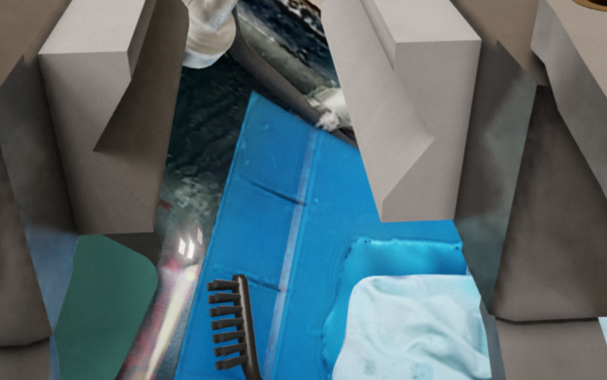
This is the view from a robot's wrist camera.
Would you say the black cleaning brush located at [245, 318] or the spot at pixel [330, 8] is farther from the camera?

black cleaning brush located at [245, 318]

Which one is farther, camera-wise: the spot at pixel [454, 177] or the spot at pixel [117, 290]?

spot at pixel [117, 290]

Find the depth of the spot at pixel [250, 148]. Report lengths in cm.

34.1

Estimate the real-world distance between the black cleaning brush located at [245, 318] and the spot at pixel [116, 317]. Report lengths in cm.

32.2

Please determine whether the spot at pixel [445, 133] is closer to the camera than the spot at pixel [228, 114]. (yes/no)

Yes

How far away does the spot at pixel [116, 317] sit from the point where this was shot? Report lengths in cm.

58.8

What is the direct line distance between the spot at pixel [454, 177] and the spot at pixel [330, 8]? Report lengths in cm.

5.5

